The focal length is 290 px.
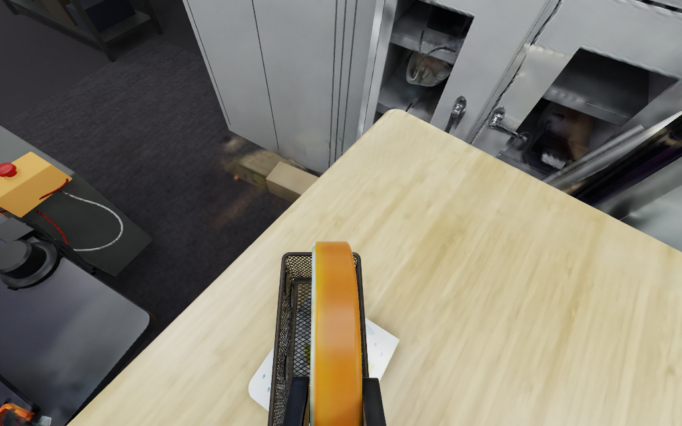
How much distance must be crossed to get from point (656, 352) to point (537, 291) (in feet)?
0.356

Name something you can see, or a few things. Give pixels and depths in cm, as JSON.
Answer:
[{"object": "black mesh organizer", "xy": [291, 291], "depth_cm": 24.4}, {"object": "orange round toy", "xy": [345, 382], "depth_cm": 11.1}]

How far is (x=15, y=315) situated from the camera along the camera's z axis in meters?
0.454

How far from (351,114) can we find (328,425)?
1084mm

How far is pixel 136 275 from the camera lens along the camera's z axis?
4.004 feet

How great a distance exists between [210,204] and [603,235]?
143.1 cm

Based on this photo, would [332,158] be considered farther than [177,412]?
Yes

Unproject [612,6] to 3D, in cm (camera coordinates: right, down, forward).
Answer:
(50.9, -38.8, 54.8)

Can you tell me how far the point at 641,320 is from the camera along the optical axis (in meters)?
0.284

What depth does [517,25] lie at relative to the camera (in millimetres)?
638

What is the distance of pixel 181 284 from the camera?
3.979 feet

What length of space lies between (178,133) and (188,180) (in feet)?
1.140

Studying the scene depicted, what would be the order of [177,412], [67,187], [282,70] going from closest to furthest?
[177,412]
[67,187]
[282,70]

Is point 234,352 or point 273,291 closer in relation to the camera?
point 234,352

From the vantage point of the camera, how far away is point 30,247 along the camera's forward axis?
1.526 feet

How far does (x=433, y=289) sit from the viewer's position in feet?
0.954

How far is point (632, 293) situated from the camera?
298mm

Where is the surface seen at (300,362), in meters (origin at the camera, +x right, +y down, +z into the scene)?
(-0.034, 0.123, 0.240)
